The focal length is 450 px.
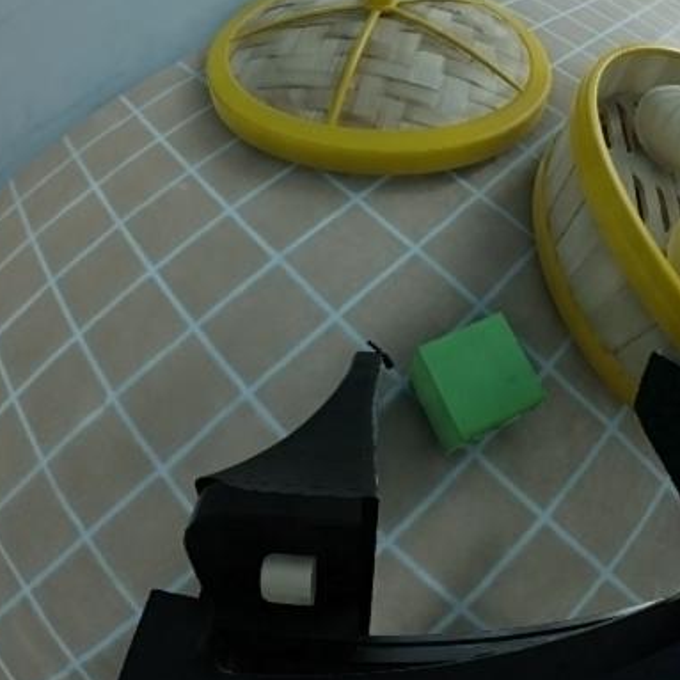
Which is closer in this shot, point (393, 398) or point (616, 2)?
point (393, 398)

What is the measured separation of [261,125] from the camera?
202 mm

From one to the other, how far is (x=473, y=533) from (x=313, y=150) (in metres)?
0.181

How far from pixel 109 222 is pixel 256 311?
10.2cm

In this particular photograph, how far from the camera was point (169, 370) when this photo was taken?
0.178 meters

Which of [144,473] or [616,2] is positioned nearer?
[144,473]

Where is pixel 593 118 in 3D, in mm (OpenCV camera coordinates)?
(97, -85, 137)

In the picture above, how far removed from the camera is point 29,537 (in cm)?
15.3

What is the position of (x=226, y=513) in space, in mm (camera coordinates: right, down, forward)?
(-13, 20, 47)

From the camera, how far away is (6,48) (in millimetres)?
166

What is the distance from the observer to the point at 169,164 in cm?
22.0

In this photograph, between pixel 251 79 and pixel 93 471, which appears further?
pixel 251 79

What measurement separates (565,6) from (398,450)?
0.399m

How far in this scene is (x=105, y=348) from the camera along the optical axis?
0.601ft

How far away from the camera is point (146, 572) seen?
0.149m

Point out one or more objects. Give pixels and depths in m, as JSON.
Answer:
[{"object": "steamer lid", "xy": [386, 64], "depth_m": 0.201}, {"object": "green cube", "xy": [473, 375], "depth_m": 0.139}, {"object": "white bun", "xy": [679, 142], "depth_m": 0.154}]

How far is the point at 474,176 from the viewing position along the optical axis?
20.8 cm

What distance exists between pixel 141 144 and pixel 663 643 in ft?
0.942
